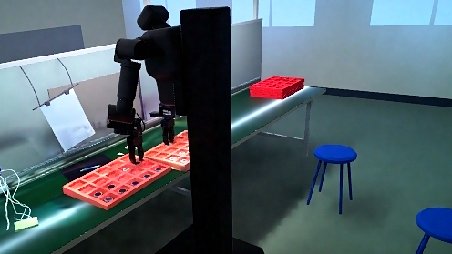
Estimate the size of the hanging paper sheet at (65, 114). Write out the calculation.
True size ≈ 29.0 cm
Edges: (56, 98), (80, 141)
Apparent size = √((80 − 56)² + (141 − 98)²) = 49 px
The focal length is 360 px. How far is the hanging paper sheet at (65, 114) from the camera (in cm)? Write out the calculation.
Distance from the camera = focal length × true size / apparent size = 360 × 29.0 / 49 = 213.1 cm
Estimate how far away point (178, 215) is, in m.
3.06
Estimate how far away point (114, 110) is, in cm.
169.8
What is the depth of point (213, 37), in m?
1.54
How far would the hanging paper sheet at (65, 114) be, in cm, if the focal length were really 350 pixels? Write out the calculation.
Distance from the camera = focal length × true size / apparent size = 350 × 29.0 / 49 = 207.1 cm
